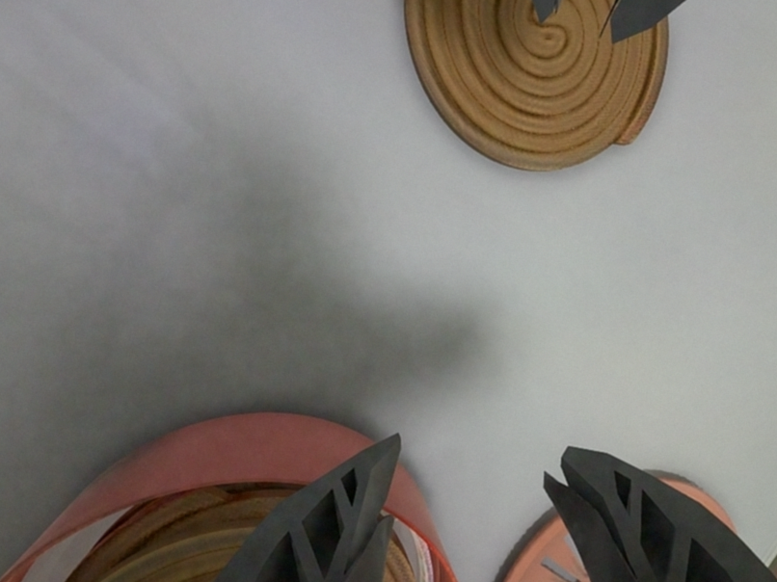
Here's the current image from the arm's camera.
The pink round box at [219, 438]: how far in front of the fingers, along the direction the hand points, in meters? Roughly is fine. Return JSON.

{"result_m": 0.03}

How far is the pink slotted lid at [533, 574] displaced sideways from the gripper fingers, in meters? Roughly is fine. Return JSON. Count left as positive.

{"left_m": -0.03}

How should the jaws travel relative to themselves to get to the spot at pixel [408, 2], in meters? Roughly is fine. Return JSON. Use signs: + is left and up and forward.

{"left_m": 0.02, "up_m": 0.13, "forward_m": 0.10}

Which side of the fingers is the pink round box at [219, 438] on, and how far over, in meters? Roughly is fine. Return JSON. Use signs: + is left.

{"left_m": 0.09}

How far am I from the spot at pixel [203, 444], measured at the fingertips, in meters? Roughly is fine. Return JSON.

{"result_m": 0.09}

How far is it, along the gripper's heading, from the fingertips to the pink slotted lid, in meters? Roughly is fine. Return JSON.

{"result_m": 0.06}

